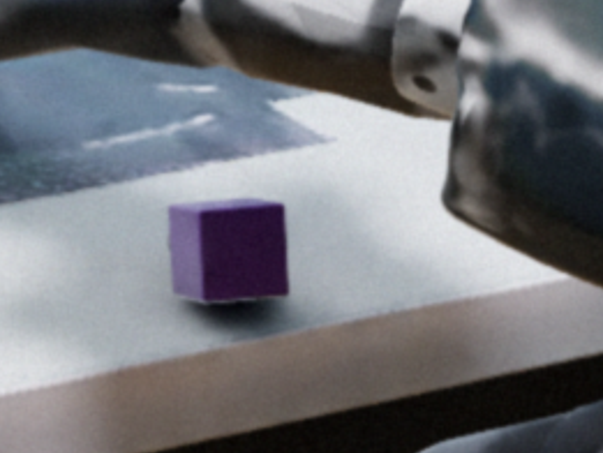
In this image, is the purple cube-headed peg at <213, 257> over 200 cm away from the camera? no
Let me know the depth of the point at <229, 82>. 94.7 cm
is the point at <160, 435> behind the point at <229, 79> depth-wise no
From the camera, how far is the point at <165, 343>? 81.6 cm
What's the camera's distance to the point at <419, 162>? 91.0 cm
